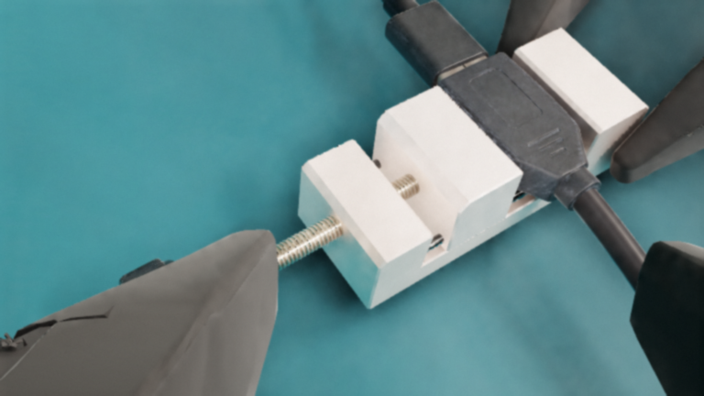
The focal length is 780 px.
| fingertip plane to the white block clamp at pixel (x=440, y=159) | 5.8 centimeters |
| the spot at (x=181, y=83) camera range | 18.2 centimeters |
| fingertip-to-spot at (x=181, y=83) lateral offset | left by 5.1 centimeters |
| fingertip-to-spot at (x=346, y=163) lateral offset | left by 1.2 centimeters |
